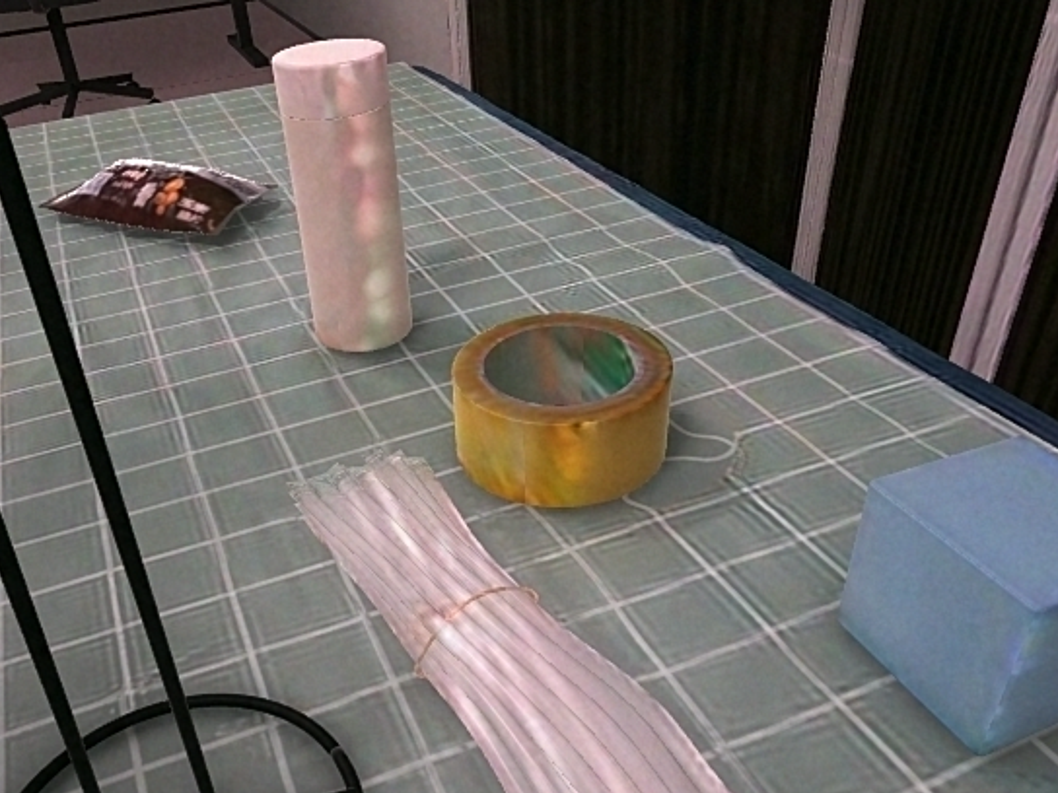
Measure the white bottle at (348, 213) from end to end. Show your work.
Actual size ≈ 13.6 cm
Endpoints: (336, 118), (366, 351)
Size in pixels = √((366 - 336)² + (351 - 118)²) = 235 px
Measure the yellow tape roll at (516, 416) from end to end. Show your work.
Actual size ≈ 9.9 cm
Endpoints: (455, 410), (669, 410)
Size in pixels = 669 - 455 = 214 px
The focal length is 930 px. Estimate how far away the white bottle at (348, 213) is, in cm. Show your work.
Depth = focal length × actual size / size in pixels = 930 × 13.6 / 235 = 53.8 cm
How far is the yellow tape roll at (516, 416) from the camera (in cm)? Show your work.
Depth = focal length × actual size / size in pixels = 930 × 9.9 / 214 = 43.0 cm
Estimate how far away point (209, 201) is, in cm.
73.7
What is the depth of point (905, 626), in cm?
32.8
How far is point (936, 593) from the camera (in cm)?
30.9
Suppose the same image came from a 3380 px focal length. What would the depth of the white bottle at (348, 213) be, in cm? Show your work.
Depth = focal length × actual size / size in pixels = 3380 × 13.6 / 235 = 195.6 cm
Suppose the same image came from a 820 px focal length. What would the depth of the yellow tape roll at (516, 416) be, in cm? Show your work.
Depth = focal length × actual size / size in pixels = 820 × 9.9 / 214 = 37.9 cm
